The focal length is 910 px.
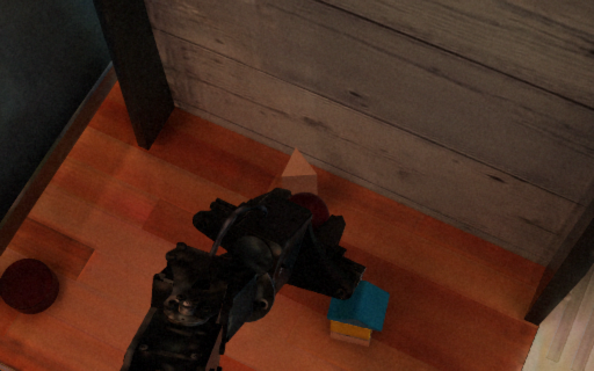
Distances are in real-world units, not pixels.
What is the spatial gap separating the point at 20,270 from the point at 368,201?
0.896 feet

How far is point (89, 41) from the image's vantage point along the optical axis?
0.831 m

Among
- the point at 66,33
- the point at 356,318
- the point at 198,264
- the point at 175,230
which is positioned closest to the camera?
the point at 198,264

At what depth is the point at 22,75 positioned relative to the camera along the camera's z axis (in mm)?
767

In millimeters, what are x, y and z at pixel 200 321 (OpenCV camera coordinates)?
(-44, 62, 413)

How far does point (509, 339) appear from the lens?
0.672m

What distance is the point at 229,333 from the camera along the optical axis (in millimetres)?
452

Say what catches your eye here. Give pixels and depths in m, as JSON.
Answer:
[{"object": "dark red cylinder", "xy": [40, 281], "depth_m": 0.682}]

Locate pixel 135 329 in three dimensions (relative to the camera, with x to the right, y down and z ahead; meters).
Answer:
(-0.122, 0.109, 0.682)

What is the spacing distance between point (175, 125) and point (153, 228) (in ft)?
0.303

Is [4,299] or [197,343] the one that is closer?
[197,343]

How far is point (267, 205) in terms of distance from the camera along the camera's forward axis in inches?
19.49

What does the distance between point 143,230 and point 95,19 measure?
0.746ft

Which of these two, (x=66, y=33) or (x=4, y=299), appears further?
(x=66, y=33)

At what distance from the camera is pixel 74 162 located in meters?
0.740

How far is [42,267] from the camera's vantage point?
0.686 m

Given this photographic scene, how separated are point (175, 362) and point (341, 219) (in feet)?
0.651

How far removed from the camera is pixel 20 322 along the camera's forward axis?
68.7 centimetres
